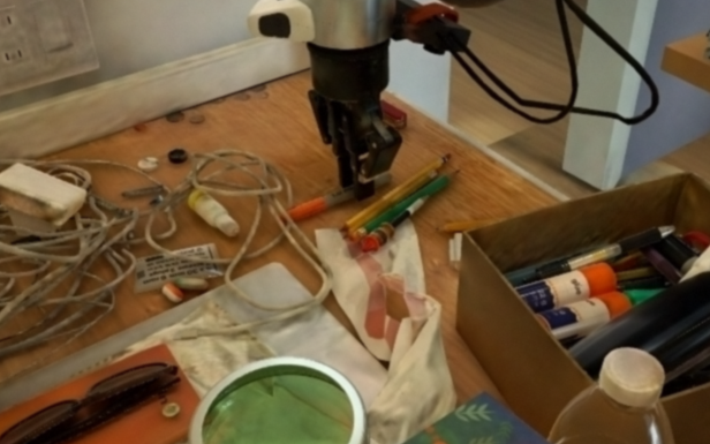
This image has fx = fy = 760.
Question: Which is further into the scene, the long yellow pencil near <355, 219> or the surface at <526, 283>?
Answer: the long yellow pencil near <355, 219>

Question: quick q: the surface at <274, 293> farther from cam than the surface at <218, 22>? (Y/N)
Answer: N

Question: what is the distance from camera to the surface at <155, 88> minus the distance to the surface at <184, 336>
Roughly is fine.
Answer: about 31 cm

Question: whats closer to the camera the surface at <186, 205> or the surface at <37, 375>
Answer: the surface at <37, 375>

